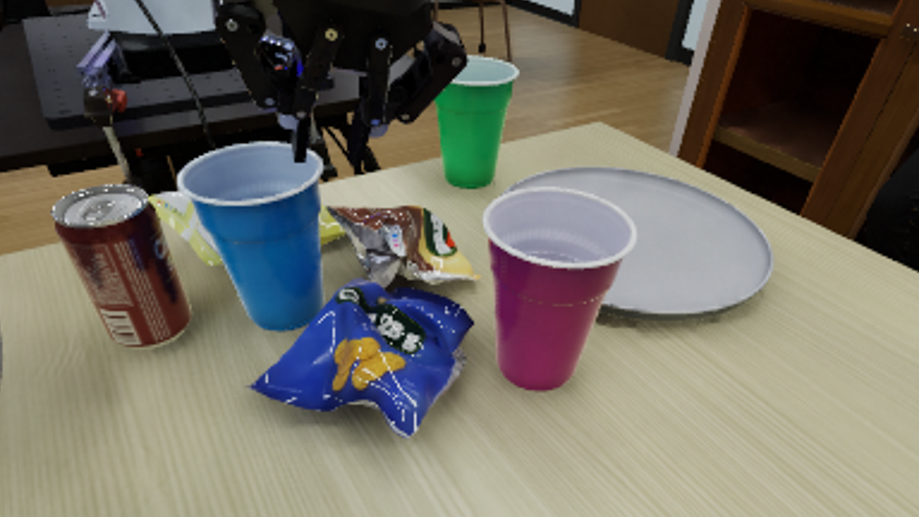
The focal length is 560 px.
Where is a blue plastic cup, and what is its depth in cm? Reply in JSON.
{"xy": [281, 207], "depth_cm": 35.0}
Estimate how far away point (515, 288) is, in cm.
32.7
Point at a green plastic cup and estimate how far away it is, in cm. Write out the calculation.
Location: (472, 156)
Opposite edges: (454, 186), (484, 57)
Span in pixels = sqrt((484 - 454)^2 + (186 - 57)^2) = 132 px
True span: about 13.9 cm
Depth = focal length * true span / span in pixels = 560 * 13.9 / 132 = 59.0 cm
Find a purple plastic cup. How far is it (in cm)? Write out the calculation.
Location: (554, 250)
Opposite edges: (556, 186), (573, 375)
Span in pixels = sqrt((573 - 556)^2 + (375 - 186)^2) = 190 px
True span: about 12.8 cm
Depth = focal length * true span / span in pixels = 560 * 12.8 / 190 = 37.7 cm
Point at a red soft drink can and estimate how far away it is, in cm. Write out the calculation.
Location: (101, 221)
Opposite edges: (89, 187), (167, 343)
Span in pixels = sqrt((167 - 89)^2 + (343 - 187)^2) = 174 px
True span: about 11.4 cm
Depth = focal length * true span / span in pixels = 560 * 11.4 / 174 = 36.7 cm
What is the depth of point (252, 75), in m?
0.297
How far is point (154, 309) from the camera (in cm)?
38.3
